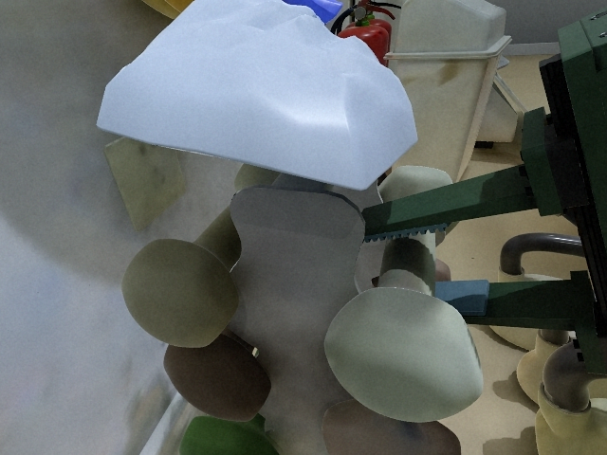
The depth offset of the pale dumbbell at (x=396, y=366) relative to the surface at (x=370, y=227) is -5.1 cm.
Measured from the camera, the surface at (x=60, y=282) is 23.8 cm away.
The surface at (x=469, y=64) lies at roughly 72.9 cm from the camera.
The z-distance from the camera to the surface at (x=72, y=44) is 22.7 cm.
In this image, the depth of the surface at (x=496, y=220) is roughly 82.5 cm.
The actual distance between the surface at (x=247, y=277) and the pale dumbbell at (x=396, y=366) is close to 8.4 cm.
